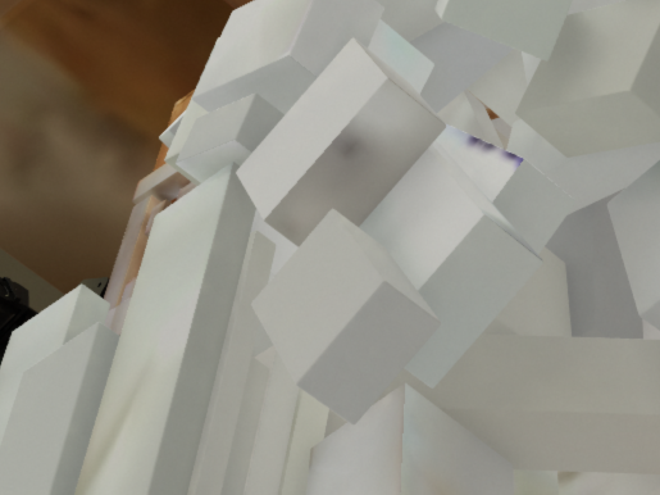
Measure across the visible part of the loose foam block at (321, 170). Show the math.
Physical span ~ 12.1 cm
Edge pixels: (272, 228), (402, 78)
Span in the image = sqrt((402 - 272)**2 + (228 - 78)**2) = 198 px
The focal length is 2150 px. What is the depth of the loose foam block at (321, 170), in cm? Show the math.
Distance = focal length * physical span / span in the image = 2150 * 12.1 / 198 = 131.4 cm
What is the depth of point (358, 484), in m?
1.237
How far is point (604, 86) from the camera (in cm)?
134.4
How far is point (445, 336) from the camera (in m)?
1.230
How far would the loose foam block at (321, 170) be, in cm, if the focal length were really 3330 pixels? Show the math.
Distance = focal length * physical span / span in the image = 3330 * 12.1 / 198 = 203.5 cm
